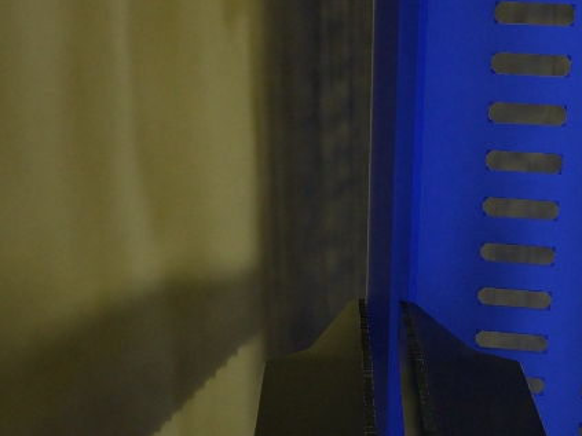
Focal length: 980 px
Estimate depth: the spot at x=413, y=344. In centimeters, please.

13cm

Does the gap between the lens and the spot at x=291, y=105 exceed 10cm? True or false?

true

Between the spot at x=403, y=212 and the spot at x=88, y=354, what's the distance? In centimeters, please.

6cm

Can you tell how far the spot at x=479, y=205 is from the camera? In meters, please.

0.15m

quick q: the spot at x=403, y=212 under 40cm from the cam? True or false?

true

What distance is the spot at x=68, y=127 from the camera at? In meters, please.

0.11m

